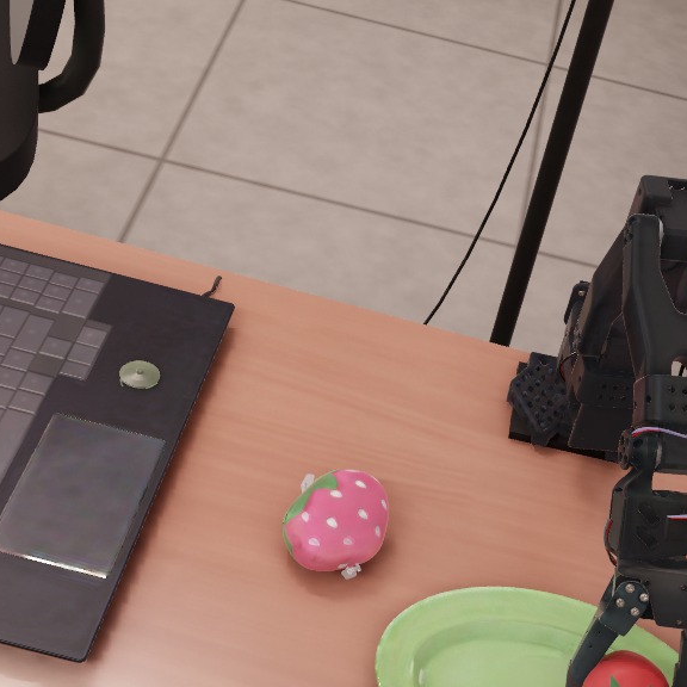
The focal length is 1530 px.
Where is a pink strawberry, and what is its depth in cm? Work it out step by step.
Position in the image: (346, 521)
Edges: (322, 571), (349, 470)
Apparent span = sqrt((349 - 322)^2 + (571 - 470)^2) = 105 px
True span ≈ 7.0 cm
Depth = focal length * true span / apparent span = 1530 * 7.0 / 105 = 102.0 cm
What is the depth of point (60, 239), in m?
1.18
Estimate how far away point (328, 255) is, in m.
2.40
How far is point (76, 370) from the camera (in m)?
1.05
